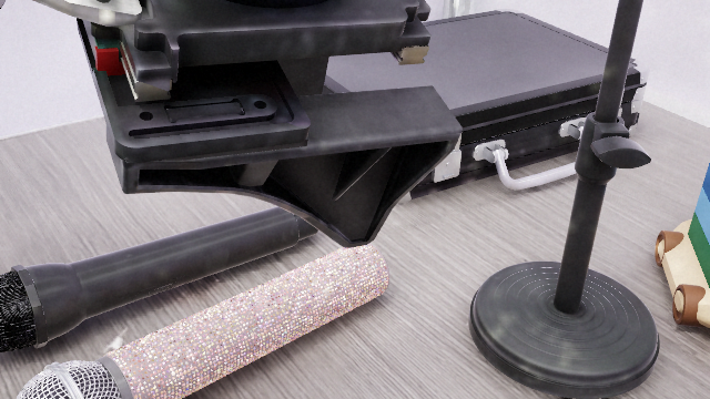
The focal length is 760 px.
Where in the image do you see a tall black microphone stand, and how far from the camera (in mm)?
(612, 335), 449 mm

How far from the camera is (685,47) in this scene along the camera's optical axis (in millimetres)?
794

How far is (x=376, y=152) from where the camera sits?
0.741 feet

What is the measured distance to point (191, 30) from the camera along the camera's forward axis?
188mm

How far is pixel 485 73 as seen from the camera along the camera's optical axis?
677 millimetres

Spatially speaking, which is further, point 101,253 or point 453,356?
point 101,253

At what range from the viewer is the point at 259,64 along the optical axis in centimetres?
21.7

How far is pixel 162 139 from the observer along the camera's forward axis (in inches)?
7.26

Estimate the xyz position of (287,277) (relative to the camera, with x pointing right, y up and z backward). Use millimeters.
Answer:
(-40, -47, -456)

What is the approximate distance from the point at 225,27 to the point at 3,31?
629 mm

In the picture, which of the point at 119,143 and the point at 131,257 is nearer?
the point at 119,143

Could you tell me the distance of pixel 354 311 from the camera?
1.617 feet

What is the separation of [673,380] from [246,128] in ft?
1.168

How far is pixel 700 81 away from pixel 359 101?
67.7 centimetres

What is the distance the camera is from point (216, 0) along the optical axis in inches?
7.86

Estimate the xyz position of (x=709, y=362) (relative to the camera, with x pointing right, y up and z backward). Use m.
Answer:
(0.216, -0.100, -0.462)

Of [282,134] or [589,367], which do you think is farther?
[589,367]

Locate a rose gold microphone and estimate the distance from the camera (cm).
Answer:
(325, 278), 46.0 cm

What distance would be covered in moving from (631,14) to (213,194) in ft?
1.176
